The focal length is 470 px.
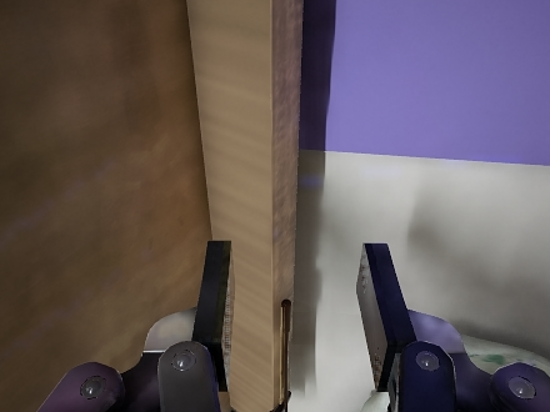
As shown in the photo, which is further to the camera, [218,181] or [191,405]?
[218,181]

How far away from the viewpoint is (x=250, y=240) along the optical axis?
0.194 meters

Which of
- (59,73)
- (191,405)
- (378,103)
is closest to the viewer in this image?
(191,405)

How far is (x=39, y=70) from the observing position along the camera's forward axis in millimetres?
118

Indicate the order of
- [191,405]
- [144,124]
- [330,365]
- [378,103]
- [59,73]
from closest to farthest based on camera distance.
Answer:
[191,405] < [59,73] < [144,124] < [378,103] < [330,365]

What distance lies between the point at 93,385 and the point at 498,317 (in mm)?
200

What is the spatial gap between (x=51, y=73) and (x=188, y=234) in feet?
0.293

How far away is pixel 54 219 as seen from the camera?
13.7cm

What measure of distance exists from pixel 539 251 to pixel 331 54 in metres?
0.124

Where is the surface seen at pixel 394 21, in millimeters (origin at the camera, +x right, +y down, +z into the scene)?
(41, -64, 164)

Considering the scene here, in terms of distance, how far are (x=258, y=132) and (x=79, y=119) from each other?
0.057m

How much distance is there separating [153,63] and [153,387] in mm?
97

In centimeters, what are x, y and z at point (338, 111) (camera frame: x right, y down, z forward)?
(2.5, -3.8, 18.8)

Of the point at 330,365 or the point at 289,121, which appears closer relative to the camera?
the point at 289,121

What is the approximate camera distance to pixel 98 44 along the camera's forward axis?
0.425 feet

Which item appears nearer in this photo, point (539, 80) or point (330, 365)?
point (539, 80)

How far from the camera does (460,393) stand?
105mm

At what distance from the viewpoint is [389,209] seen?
0.690 ft

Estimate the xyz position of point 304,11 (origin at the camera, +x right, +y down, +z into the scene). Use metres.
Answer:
(0.011, -0.070, 0.169)

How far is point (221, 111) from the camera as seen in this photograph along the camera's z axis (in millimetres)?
166

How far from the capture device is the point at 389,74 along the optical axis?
0.573 ft

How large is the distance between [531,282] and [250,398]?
162mm

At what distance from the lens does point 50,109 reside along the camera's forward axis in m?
0.124
